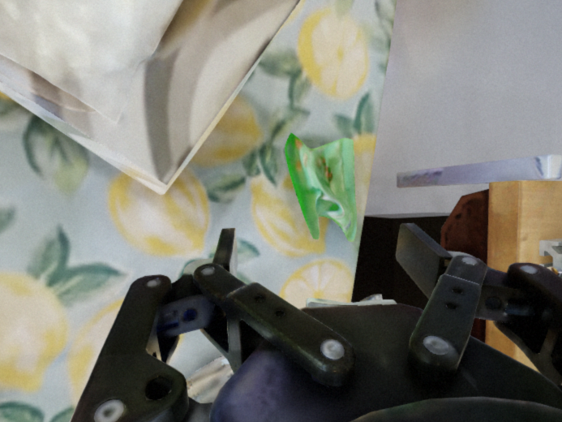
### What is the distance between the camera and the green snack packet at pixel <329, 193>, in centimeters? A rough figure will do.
25 centimeters

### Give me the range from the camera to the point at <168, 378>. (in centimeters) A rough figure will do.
7 centimeters

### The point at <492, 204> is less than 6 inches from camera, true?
no

